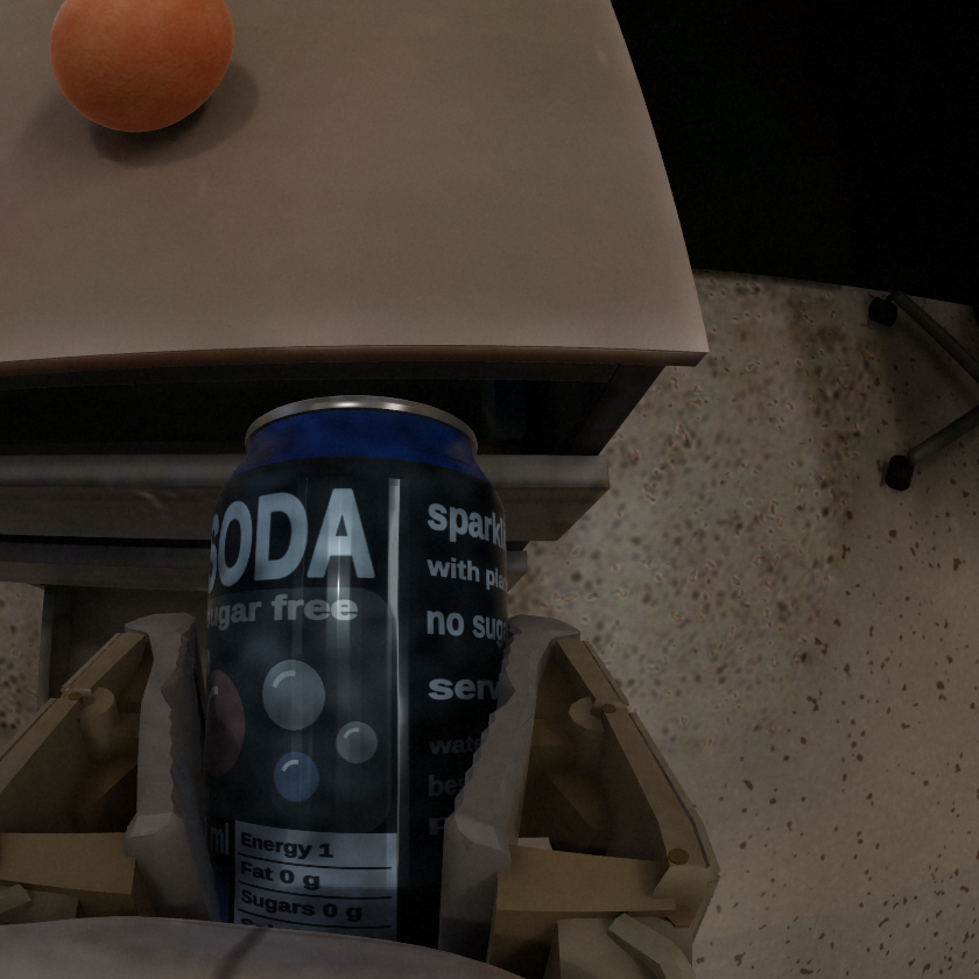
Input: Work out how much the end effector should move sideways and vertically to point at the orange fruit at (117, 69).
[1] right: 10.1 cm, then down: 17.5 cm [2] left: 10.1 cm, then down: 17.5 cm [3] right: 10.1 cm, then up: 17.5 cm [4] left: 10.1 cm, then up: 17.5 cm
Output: [4] left: 10.1 cm, then up: 17.5 cm
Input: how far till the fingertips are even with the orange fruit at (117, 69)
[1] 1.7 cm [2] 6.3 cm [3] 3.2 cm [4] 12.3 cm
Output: [4] 12.3 cm
